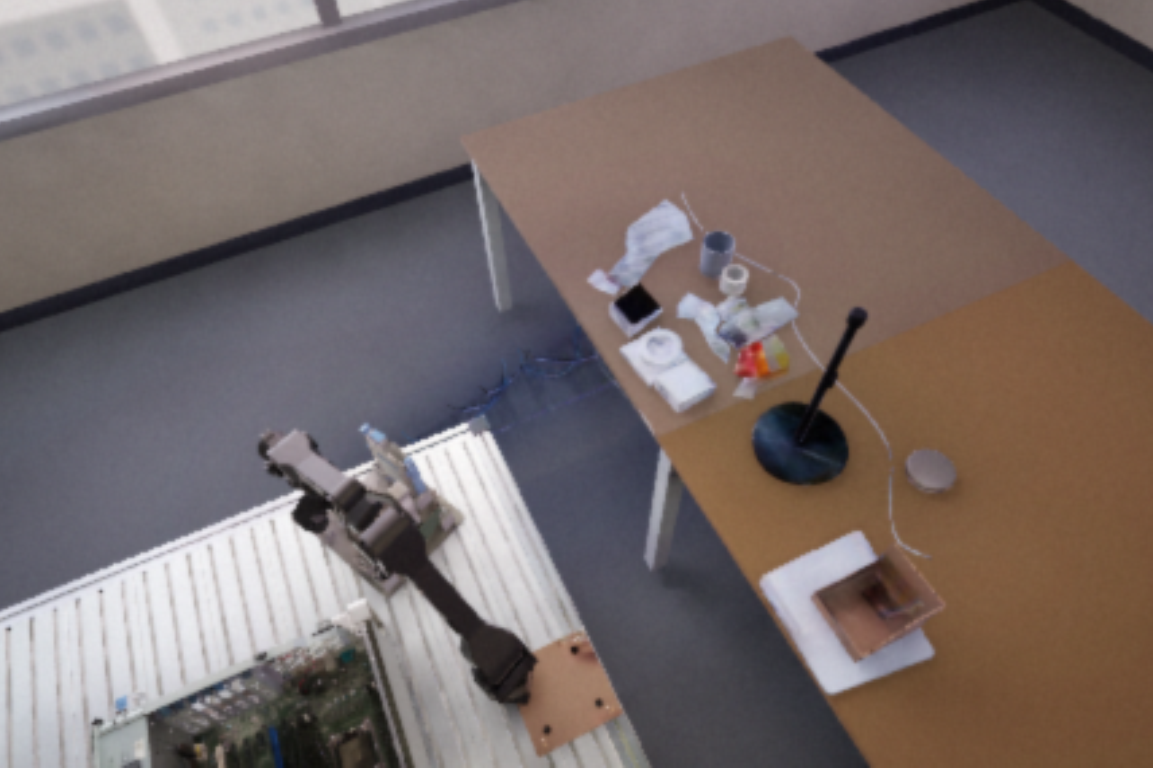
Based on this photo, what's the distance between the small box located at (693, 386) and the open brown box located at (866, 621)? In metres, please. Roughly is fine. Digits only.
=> 0.6
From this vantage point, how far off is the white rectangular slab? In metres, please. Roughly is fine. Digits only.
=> 1.4
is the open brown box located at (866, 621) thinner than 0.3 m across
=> Yep.
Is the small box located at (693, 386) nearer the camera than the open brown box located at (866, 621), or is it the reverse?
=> open brown box
